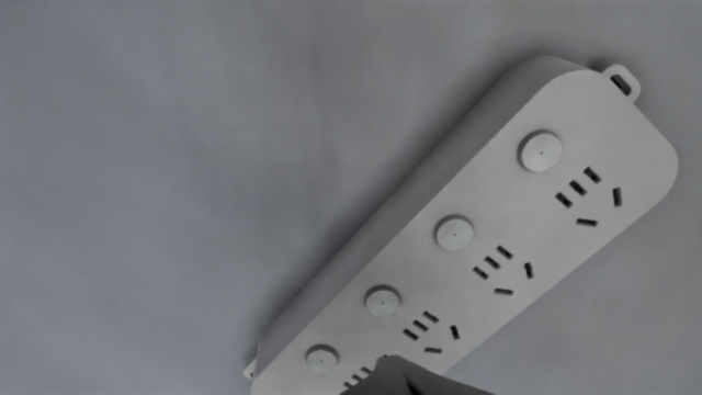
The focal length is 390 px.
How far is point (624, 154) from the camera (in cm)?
13.6
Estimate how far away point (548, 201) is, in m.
0.144
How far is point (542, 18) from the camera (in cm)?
14.6
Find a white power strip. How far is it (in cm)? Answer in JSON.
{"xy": [581, 178], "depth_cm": 14.0}
